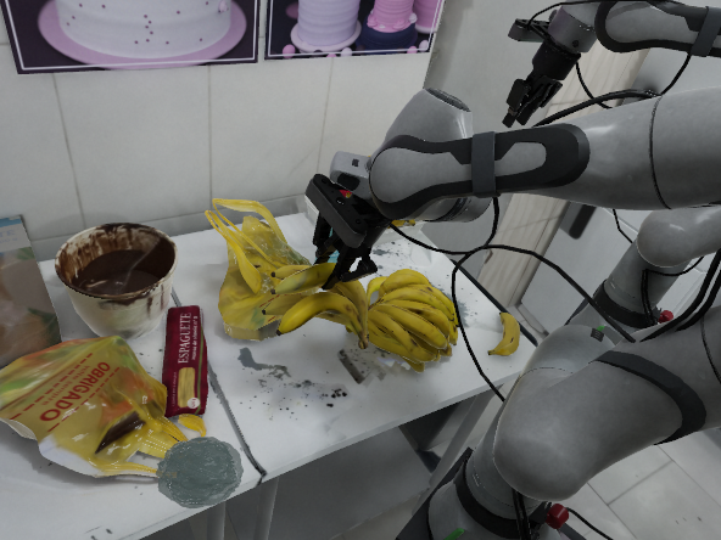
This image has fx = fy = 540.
Estimate depth: the grey-green crumpled blob @ <214, 478>. (in millimetres)
about 824 millimeters
Estimate depth: the yellow shopping bag @ <77, 400>. (in millimetres)
about 819 millimeters
Estimate depth: the dark red pasta packet @ <185, 354>. (in millimetres)
about 1024 millimeters
